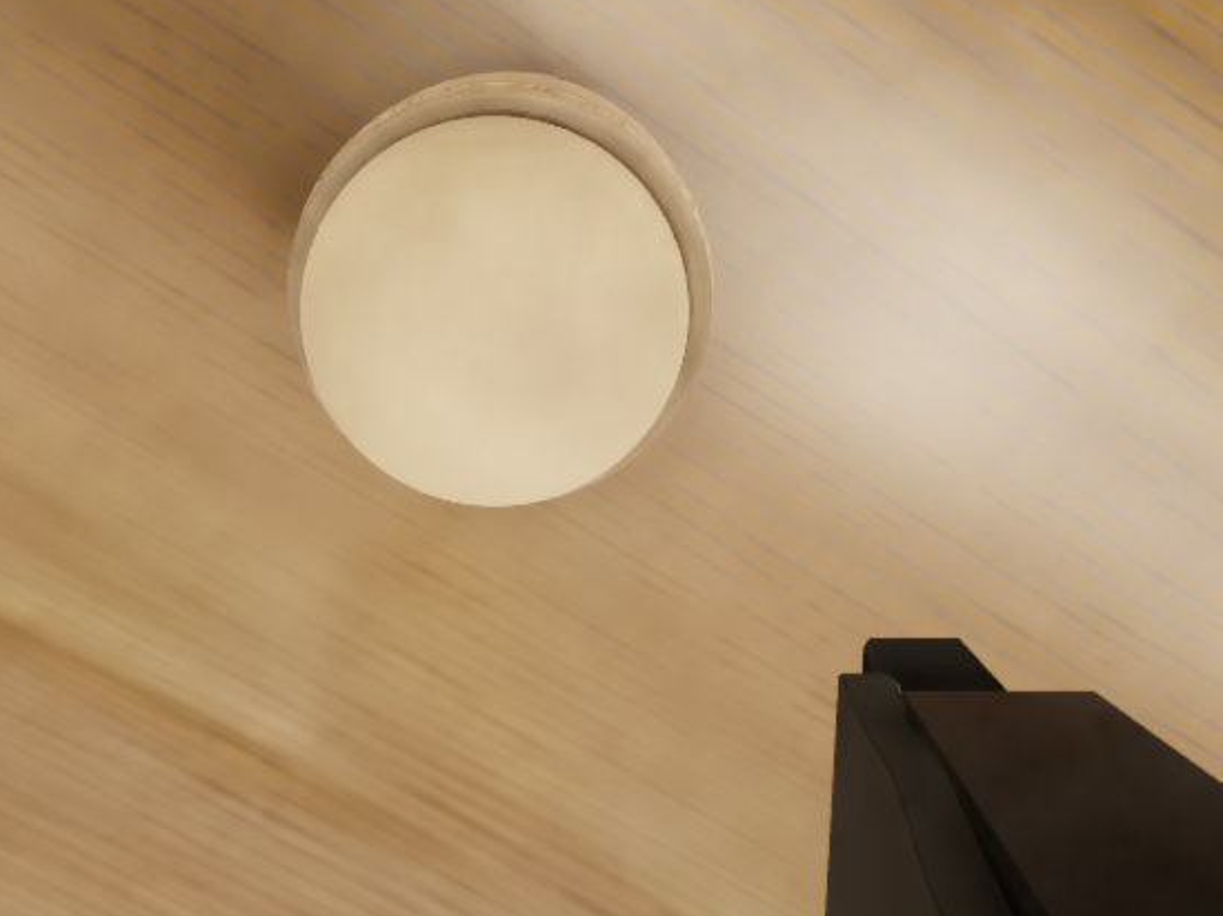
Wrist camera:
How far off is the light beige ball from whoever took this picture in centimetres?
11.9
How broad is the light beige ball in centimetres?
3.9
